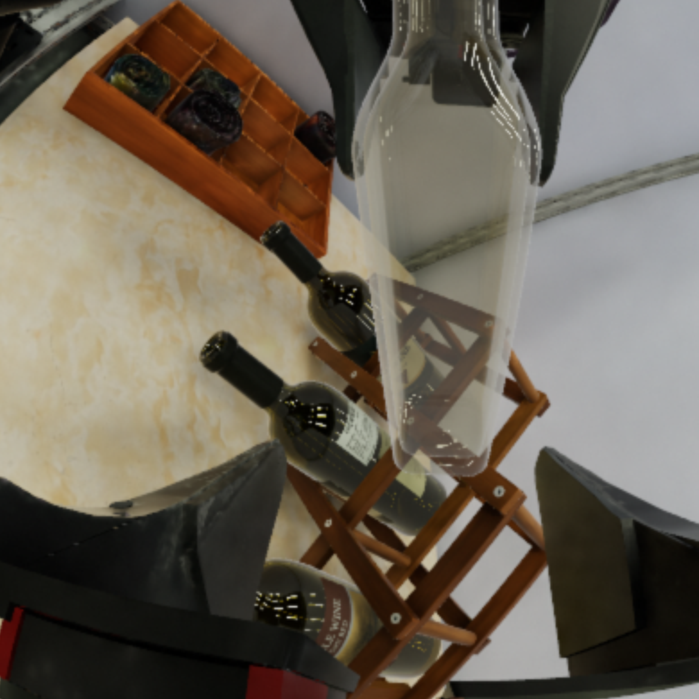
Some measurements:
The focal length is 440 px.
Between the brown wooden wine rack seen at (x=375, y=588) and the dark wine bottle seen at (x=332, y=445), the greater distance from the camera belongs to the dark wine bottle.
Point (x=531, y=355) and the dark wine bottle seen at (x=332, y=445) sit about 44.1 cm from each other.
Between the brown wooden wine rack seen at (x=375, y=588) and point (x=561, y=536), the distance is 19.3 cm.
